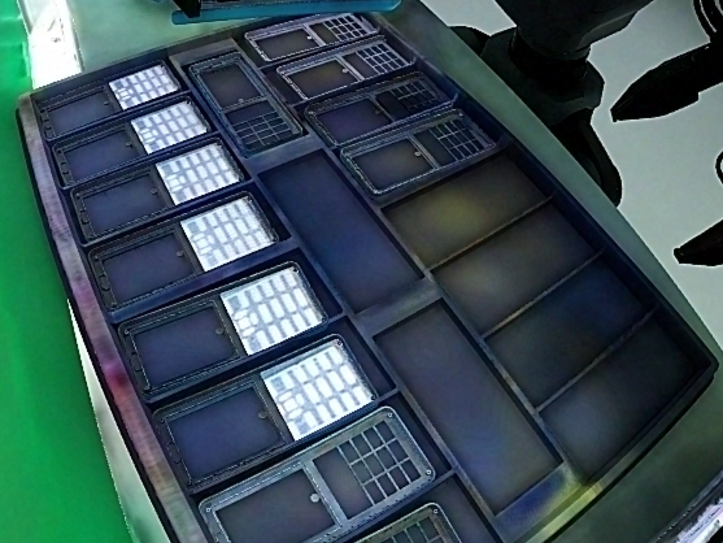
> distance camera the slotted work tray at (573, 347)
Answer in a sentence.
From where the picture was taken, the slotted work tray at (573, 347) is about 0.398m away.
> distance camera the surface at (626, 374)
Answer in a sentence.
From where the picture was taken, the surface at (626, 374) is about 0.390m away.
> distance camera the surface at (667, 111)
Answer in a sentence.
From where the picture was taken, the surface at (667, 111) is about 0.277m away.
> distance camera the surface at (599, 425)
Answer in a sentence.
From where the picture was taken, the surface at (599, 425) is about 0.367m away.
